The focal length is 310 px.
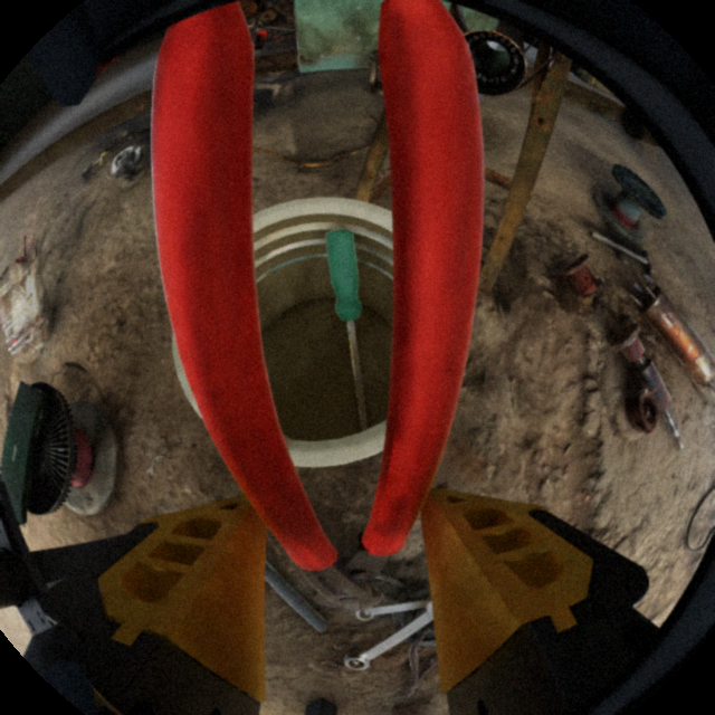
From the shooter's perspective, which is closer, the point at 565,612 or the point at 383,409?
the point at 565,612

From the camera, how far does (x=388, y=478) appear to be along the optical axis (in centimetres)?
6.9

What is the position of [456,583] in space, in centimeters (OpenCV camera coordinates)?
(2.1, 4.9, 5.2)

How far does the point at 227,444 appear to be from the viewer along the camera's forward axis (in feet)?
0.17

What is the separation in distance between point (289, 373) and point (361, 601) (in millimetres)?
339

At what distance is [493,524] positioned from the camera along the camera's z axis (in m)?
0.07

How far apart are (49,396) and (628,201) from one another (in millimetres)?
1600

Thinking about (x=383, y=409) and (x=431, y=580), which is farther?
(x=383, y=409)

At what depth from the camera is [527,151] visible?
32.2 centimetres

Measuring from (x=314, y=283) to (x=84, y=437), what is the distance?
0.56m

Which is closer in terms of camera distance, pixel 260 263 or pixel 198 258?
pixel 198 258

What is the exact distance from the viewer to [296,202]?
0.30m

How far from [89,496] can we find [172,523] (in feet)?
2.18

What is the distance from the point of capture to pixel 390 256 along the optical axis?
343 mm

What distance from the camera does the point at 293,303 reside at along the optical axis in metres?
0.46

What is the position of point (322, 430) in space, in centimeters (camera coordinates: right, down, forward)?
(-4.7, 9.8, 40.6)

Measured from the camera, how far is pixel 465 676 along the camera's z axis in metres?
0.04
